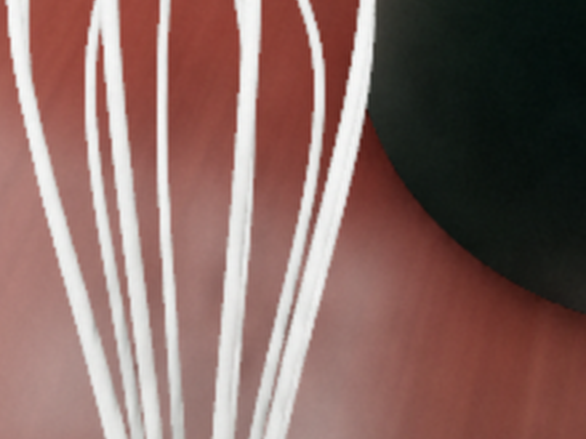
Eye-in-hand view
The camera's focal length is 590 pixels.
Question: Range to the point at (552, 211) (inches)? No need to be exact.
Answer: 5 in

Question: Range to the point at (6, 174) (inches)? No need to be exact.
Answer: 6 in

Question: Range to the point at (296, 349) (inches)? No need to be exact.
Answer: 3 in

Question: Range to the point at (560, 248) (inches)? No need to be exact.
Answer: 5 in

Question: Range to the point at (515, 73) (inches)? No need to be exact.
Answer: 4 in

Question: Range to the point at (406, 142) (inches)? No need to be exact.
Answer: 6 in

